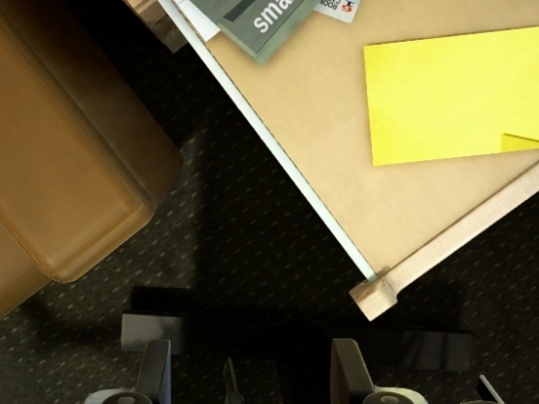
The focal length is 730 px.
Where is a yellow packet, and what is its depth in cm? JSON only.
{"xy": [460, 107], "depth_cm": 56.8}
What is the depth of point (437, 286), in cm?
130.9
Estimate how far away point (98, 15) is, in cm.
123.5
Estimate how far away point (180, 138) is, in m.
1.268
